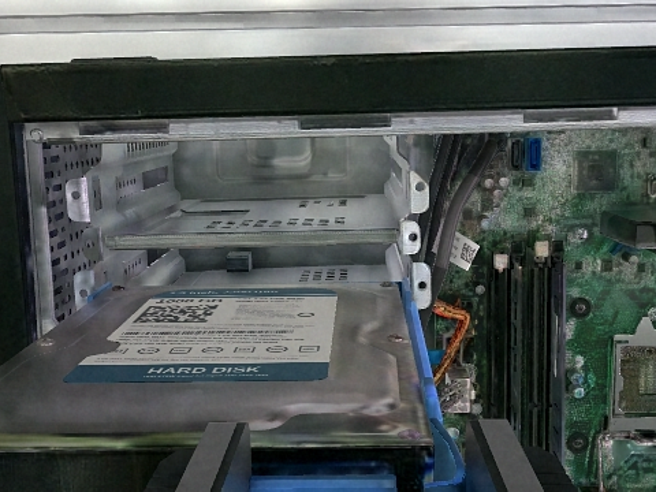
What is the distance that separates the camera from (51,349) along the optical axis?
0.733 feet

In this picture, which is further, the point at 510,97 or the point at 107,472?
the point at 510,97

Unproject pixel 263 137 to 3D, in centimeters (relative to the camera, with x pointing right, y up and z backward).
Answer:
(-2.2, 3.7, -29.5)

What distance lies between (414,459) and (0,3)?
0.397 m

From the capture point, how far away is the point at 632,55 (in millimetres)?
280

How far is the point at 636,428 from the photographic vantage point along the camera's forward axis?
1.511ft

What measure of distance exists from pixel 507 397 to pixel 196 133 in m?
0.248

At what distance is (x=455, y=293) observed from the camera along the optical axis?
45.6cm

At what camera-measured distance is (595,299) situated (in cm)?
45.4

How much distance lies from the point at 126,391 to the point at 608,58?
0.190 metres

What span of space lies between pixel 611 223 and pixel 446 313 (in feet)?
0.299

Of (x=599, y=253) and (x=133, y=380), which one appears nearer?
(x=133, y=380)

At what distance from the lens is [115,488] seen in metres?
0.157

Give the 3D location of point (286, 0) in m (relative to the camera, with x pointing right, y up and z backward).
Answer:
(-0.022, 0.130, -0.455)

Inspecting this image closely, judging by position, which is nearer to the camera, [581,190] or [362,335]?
[362,335]

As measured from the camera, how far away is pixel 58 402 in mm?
178

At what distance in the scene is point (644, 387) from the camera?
461 millimetres
